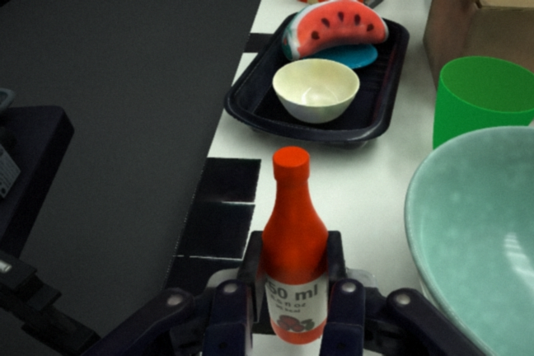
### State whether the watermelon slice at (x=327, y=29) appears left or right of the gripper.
Right.

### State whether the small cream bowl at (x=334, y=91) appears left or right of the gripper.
Right.

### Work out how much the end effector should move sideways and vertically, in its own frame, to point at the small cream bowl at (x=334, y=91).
Right by 1.1 in and up by 0.9 in.

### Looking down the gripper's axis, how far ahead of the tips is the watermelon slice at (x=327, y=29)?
11.6 in.

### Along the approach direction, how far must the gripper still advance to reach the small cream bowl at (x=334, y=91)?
9.7 in.

